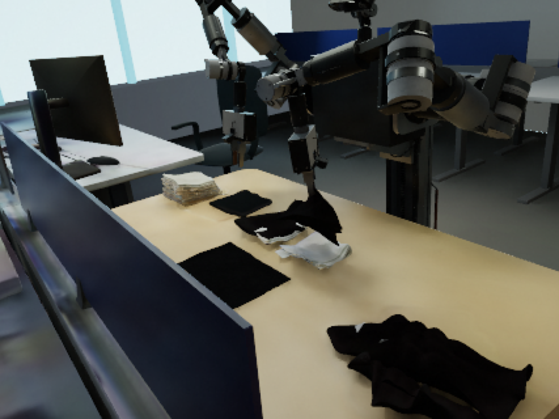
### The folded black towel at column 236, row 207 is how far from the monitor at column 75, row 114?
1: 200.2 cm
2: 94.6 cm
2

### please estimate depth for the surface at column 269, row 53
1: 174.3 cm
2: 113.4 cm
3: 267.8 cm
1

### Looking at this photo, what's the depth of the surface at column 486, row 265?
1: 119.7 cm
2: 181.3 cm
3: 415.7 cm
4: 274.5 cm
1

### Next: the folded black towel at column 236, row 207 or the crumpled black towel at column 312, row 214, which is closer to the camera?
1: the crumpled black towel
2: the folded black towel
1

